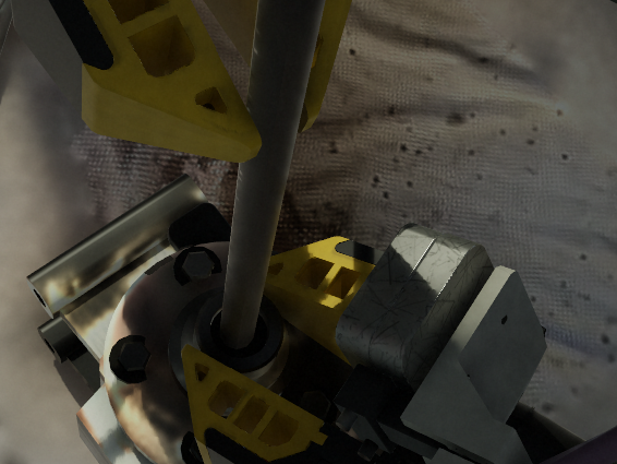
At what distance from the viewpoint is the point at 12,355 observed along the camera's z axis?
56.8 centimetres

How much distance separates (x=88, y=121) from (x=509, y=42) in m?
0.405

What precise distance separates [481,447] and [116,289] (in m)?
0.226

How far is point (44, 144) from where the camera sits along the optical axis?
0.593 meters

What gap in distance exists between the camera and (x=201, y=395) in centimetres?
39.7

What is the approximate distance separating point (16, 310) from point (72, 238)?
4.2 cm

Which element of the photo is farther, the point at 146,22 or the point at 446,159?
the point at 446,159

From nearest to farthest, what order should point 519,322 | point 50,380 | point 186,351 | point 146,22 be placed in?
point 146,22 → point 519,322 → point 186,351 → point 50,380

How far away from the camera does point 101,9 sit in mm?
244

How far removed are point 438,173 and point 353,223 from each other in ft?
0.173

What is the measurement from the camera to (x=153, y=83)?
9.81 inches

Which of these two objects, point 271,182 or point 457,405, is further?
point 457,405

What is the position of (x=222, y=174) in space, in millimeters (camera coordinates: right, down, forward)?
(-42, -28, 606)

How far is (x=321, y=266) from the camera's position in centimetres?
41.9

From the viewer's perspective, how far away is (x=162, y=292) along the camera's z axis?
456mm

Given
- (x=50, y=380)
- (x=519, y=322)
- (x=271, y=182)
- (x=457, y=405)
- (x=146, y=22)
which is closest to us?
(x=146, y=22)

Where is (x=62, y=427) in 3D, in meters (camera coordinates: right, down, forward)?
(-0.111, 0.088, 0.563)

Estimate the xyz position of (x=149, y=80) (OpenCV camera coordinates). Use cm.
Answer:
(-3.2, -3.0, 24.9)

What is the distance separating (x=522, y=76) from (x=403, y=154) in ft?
0.252

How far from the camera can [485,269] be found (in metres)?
0.334

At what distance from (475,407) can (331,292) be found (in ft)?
0.376

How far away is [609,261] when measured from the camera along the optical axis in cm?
62.5

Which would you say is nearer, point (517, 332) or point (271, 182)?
point (271, 182)
